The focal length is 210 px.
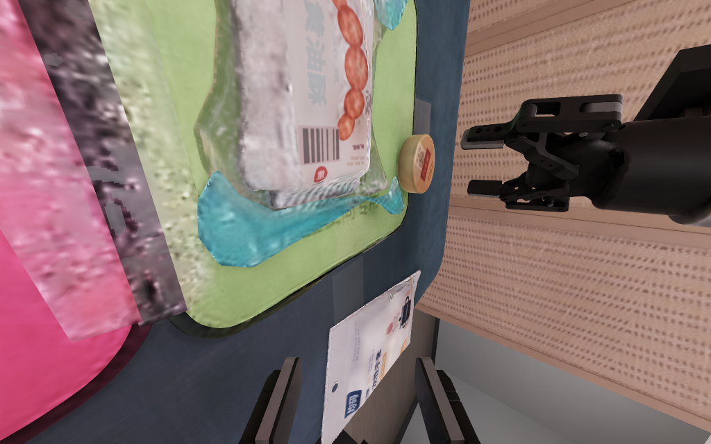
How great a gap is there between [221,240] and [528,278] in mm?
869

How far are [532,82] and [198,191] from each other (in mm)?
867

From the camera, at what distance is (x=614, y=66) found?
1.692ft

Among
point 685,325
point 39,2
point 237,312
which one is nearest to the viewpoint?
point 39,2

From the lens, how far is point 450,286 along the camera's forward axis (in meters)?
0.85

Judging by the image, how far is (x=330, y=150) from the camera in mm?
143

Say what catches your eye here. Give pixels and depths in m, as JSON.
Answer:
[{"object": "round tan cylinder", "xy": [423, 148], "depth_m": 0.274}]

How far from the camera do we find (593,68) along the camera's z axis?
0.54 metres

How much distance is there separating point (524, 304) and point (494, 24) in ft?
2.95

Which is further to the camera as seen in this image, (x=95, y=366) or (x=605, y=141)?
(x=605, y=141)

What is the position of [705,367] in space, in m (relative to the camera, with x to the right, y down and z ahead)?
(0.842, 0.350, 0.509)

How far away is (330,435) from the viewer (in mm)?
257

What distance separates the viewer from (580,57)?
0.55 metres

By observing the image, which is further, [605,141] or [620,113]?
[605,141]

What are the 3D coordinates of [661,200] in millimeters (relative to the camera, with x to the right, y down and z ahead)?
(230, -16, 159)

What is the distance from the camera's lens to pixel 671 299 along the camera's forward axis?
51.7 cm

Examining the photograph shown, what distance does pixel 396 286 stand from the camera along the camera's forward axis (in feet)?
1.12

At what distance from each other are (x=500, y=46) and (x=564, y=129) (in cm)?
73.1
